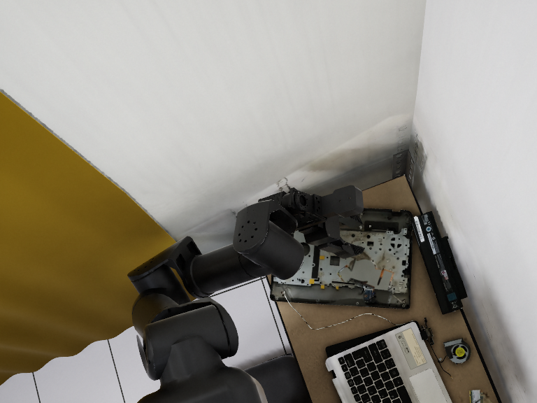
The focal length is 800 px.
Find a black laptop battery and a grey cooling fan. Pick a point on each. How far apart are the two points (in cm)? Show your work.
Black laptop battery: at (443, 259), depth ≈ 163.3 cm
Grey cooling fan: at (460, 353), depth ≈ 159.8 cm
Difference in the image plane ≈ 18.6 cm
Depth difference = 163.3 - 159.8 = 3.5 cm
Straight-line distance = √(difference in the image plane² + depth difference²) = √(18.6² + 3.5²) = 18.9 cm
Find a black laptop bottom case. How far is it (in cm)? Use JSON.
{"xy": [402, 219], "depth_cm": 168.3}
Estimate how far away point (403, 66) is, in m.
1.31
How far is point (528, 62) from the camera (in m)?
0.77
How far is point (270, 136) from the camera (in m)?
1.38
